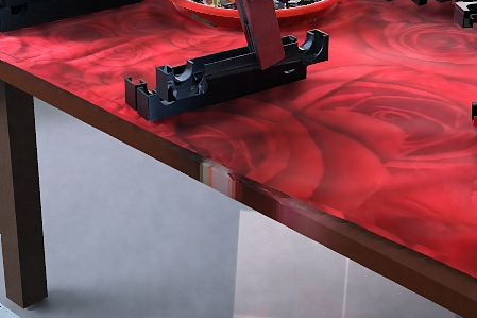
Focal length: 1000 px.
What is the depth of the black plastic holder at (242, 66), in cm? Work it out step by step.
Real size ≈ 3.7 cm
Opposite edges: (238, 47), (246, 81)
Size in the image = √((246 - 238)² + (81 - 47)²) = 35 px
Distance from the camera = focal length · real size / size in the image = 1000 · 3.7 / 35 = 105.7 cm
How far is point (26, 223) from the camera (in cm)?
150.1
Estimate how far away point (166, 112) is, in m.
0.997
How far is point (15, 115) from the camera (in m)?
1.427
